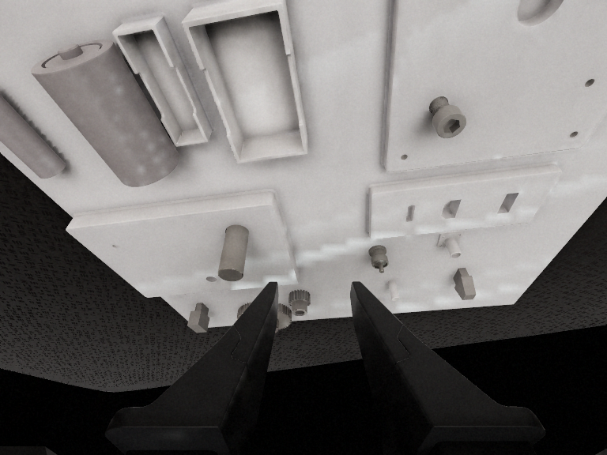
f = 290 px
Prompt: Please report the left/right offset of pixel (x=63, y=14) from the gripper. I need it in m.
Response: My estimate is 0.106 m left.

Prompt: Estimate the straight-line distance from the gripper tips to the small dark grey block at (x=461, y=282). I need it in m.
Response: roughly 0.190 m

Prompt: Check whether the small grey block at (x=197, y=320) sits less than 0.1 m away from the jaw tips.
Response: No.

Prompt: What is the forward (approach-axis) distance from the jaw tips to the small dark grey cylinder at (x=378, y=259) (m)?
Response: About 0.080 m.

